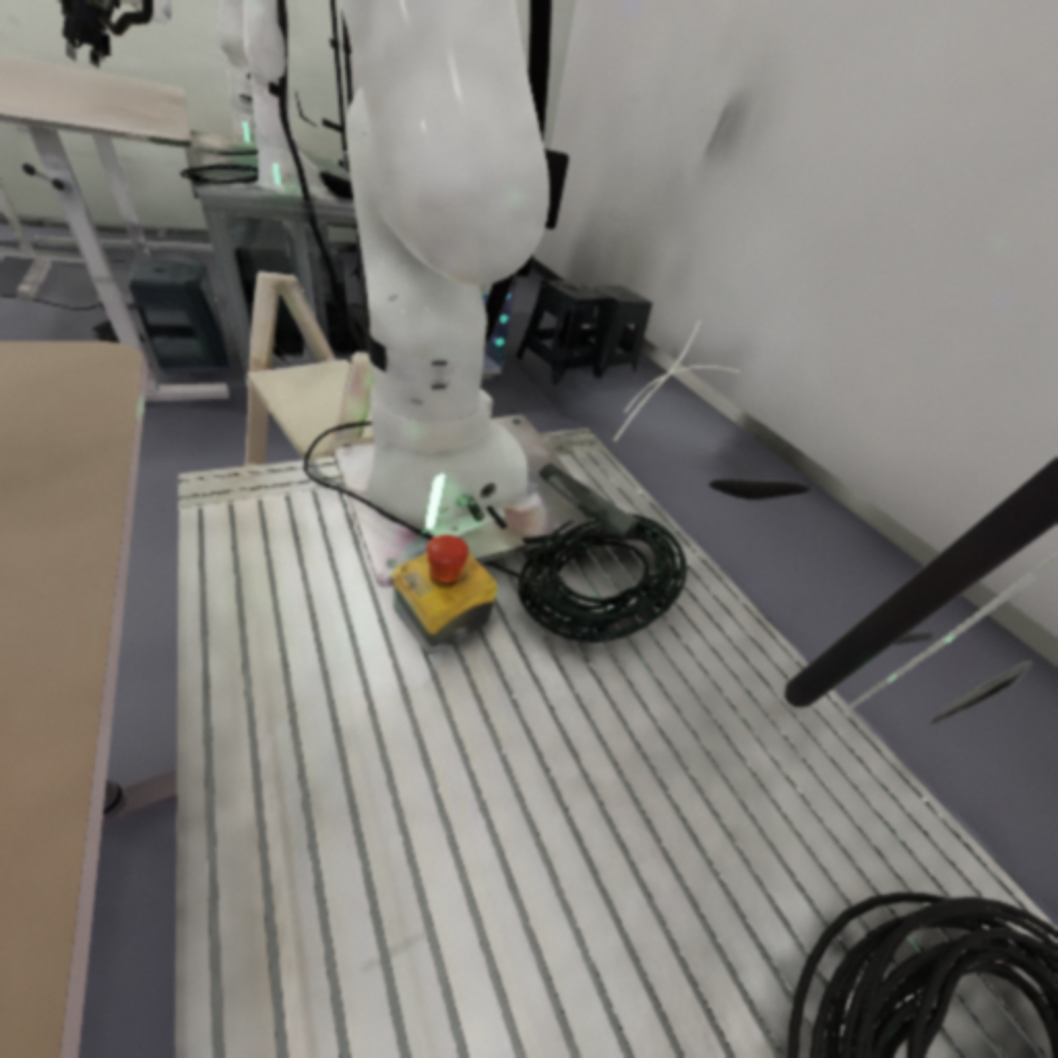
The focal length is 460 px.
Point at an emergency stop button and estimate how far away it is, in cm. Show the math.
Position in the image: (437, 600)
Endpoints: (403, 623), (481, 564)
Size in pixels = √((481 - 403)² + (623 - 564)²) = 98 px
True size ≈ 9.6 cm
Depth = focal length · true size / size in pixels = 460 · 9.6 / 98 = 45.1 cm
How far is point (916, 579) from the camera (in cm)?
26.0
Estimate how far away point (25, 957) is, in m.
0.179
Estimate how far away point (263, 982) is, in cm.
27.6
